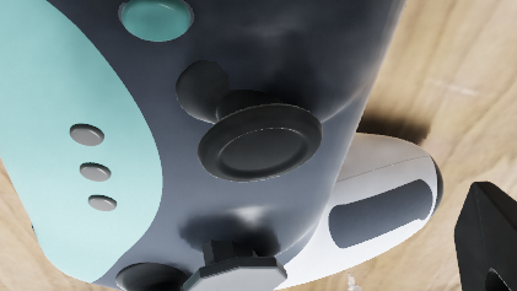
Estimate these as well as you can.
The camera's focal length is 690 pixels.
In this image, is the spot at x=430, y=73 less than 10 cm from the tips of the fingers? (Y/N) Y
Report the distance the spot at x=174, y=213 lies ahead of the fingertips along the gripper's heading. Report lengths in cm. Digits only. 0.7
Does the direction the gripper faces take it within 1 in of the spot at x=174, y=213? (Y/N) Y
